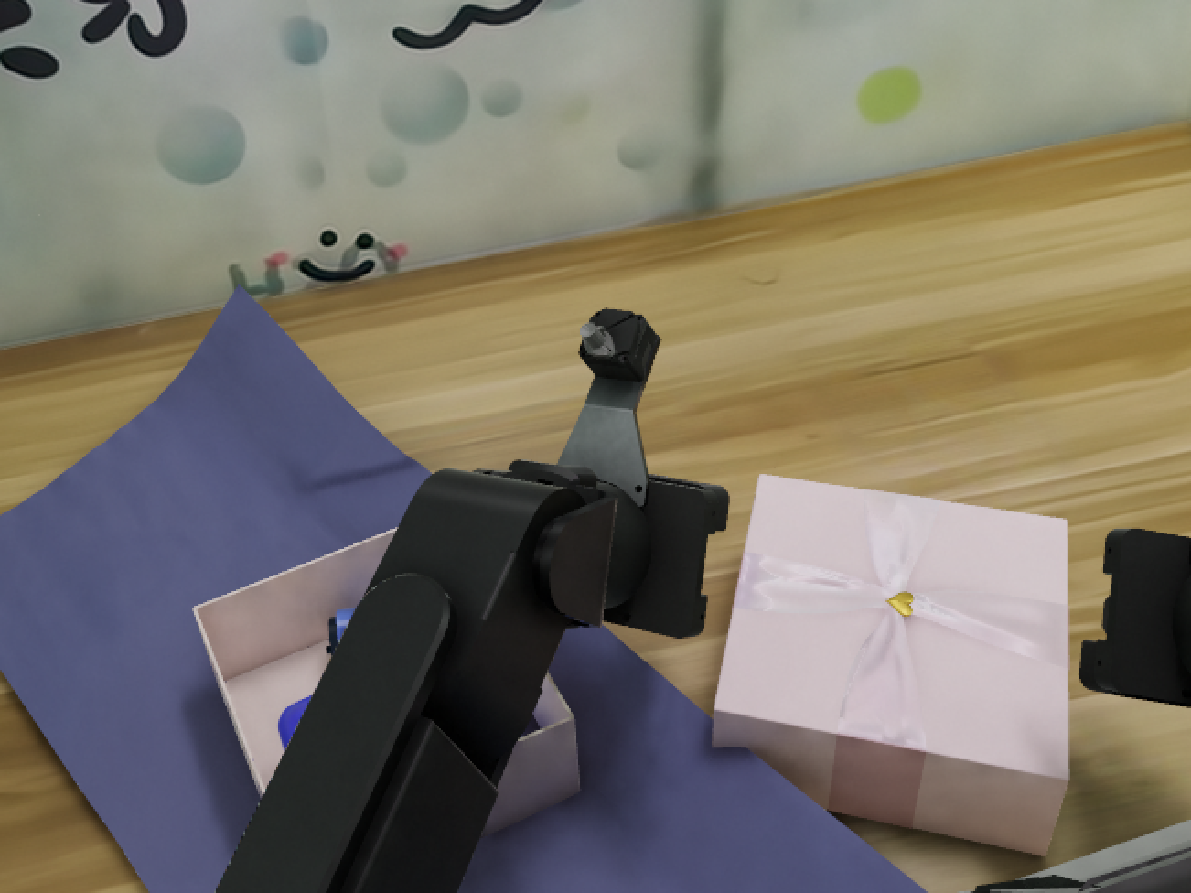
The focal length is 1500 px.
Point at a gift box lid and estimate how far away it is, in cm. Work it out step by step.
Position in the image: (939, 643)
Edges: (876, 820), (937, 499)
Span in the image = sqrt((937 - 876)^2 + (820 - 499)^2) = 327 px
Real span: about 16.8 cm
Distance from the camera = focal length * real span / span in the image = 1500 * 16.8 / 327 = 77.1 cm
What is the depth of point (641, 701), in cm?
76.3
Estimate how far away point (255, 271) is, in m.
1.07
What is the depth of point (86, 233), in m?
1.02
